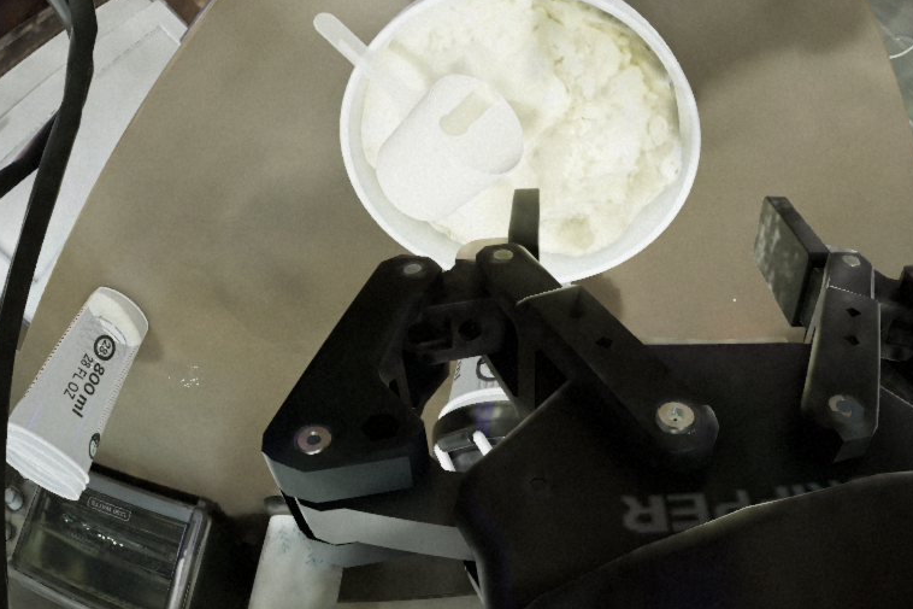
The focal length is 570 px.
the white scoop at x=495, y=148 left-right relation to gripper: left
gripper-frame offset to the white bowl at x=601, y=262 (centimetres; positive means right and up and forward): [-0.2, -7.7, 10.5]
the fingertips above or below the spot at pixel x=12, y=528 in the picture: above
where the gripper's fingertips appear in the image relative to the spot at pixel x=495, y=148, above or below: below
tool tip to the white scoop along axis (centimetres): 8.3
